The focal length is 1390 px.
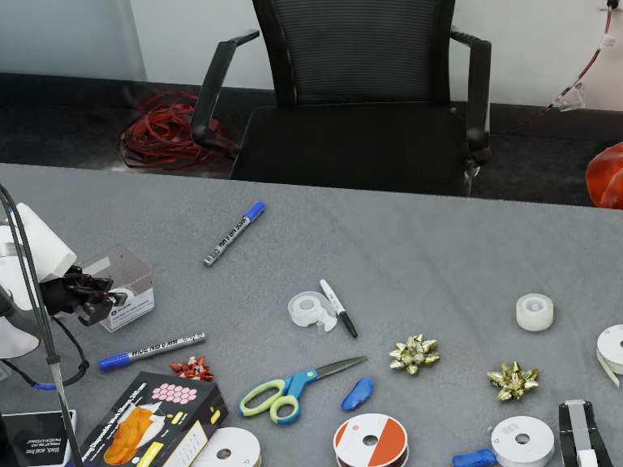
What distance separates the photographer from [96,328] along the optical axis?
2.138 meters

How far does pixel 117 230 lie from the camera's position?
232.3 centimetres

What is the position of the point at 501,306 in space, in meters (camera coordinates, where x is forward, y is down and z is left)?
(2.078, 0.110, -0.284)

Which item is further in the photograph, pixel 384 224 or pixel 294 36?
pixel 294 36

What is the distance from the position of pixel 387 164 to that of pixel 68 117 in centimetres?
140.9

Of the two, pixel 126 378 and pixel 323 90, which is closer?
pixel 126 378

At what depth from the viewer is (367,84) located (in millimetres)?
3034

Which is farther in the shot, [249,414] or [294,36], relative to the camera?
[294,36]

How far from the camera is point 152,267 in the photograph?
7.345 feet

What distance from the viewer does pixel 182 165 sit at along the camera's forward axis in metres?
3.697

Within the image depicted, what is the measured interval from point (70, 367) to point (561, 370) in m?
0.721

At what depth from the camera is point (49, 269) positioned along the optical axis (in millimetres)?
1875

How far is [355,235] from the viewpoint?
2.243 metres

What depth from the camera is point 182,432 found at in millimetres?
1847

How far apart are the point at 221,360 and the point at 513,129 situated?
5.025ft

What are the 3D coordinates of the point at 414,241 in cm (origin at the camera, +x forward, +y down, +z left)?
(221.8, 1.2, -16.5)

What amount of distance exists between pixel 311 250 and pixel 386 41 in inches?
33.54
